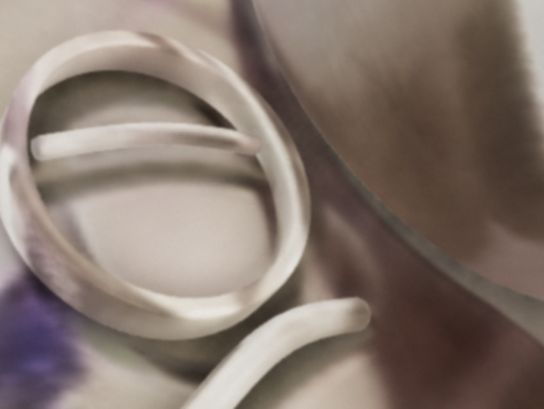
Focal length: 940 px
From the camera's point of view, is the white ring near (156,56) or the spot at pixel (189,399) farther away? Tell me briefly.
The white ring near (156,56) is farther.
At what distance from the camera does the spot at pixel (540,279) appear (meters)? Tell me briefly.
Around 0.246 metres.
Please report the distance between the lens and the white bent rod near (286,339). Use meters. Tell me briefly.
About 0.211 metres from the camera.
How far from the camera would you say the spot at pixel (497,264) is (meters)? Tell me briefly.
Looks like 0.246 metres.
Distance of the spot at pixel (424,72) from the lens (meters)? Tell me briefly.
Roughly 0.206 metres from the viewpoint.
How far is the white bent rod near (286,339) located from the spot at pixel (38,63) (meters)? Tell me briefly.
I'd say 0.084 metres.
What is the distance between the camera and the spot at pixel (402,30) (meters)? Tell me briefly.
Approximately 0.205 metres.
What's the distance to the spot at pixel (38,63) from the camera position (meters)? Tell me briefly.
I'd estimate 0.216 metres.
